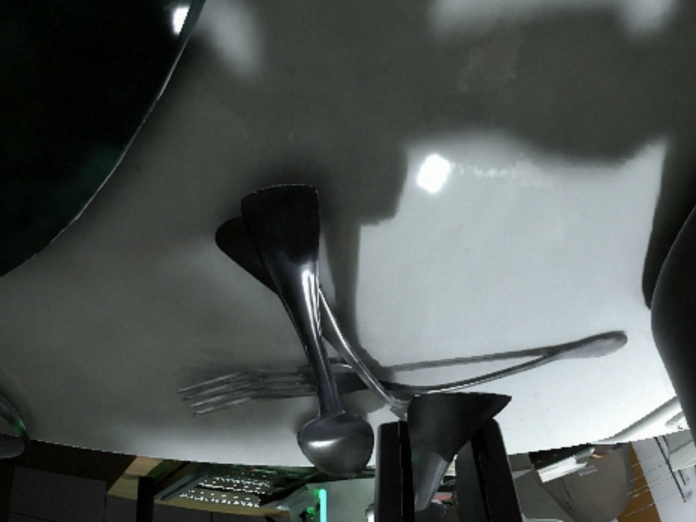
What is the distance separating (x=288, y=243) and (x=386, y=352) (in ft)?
0.230

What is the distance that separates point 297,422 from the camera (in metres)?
0.192

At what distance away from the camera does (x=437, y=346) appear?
150mm

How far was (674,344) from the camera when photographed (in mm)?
111

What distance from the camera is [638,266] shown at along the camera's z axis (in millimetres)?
126

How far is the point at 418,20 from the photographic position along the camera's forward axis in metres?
0.068

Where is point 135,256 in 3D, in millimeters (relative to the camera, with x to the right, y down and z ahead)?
(-57, -2, 103)

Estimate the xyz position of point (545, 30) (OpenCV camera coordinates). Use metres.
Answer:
(0.037, -0.046, 0.068)

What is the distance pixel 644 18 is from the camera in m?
0.064

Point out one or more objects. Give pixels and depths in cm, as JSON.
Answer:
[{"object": "spoon", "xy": [282, 220], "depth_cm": 9.2}, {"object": "fork", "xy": [186, 389], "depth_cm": 14.3}]

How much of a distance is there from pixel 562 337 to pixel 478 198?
0.303ft

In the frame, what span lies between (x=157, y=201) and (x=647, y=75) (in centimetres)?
11.7

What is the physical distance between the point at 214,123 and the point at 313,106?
20mm

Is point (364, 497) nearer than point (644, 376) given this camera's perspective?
No

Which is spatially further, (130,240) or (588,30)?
(130,240)

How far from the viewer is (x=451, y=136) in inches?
3.42

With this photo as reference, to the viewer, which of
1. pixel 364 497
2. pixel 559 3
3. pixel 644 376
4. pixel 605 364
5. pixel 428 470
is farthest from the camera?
pixel 364 497

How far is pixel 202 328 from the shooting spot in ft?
0.424
